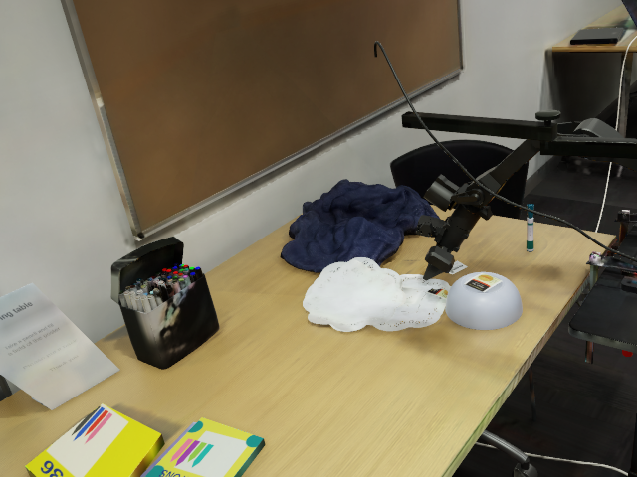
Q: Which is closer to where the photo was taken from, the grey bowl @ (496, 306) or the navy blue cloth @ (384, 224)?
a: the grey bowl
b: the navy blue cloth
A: a
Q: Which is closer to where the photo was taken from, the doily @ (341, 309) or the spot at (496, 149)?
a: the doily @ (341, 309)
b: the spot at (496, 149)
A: a
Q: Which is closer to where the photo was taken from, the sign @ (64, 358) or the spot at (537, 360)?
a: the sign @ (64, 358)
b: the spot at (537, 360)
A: a
